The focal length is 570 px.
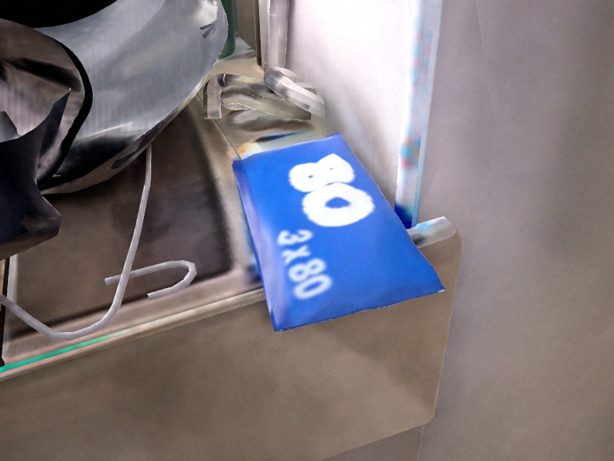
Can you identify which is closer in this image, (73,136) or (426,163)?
(426,163)

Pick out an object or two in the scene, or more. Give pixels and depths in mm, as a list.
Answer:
- blue tissue pack (297, 244): 236 mm
- thin curved tube (132, 250): 247 mm

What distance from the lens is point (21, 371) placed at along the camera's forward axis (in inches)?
8.55

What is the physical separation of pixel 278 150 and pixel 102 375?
0.482 feet

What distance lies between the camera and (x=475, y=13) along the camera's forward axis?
227 mm

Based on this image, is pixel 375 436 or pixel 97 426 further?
pixel 375 436

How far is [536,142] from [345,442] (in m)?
0.182

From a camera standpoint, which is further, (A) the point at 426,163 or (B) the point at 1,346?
(A) the point at 426,163

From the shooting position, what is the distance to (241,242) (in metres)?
0.273

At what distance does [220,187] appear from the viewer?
1.044 feet

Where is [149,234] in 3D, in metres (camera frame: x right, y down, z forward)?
(-0.078, 0.002, 0.284)

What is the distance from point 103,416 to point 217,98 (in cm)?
22.0

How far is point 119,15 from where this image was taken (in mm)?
419

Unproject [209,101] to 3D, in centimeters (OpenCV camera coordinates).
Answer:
(-6.5, -8.5, 37.5)

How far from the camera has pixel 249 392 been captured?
257 millimetres

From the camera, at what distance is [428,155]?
256 millimetres

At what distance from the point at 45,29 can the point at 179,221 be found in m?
0.239

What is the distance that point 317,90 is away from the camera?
35.9cm
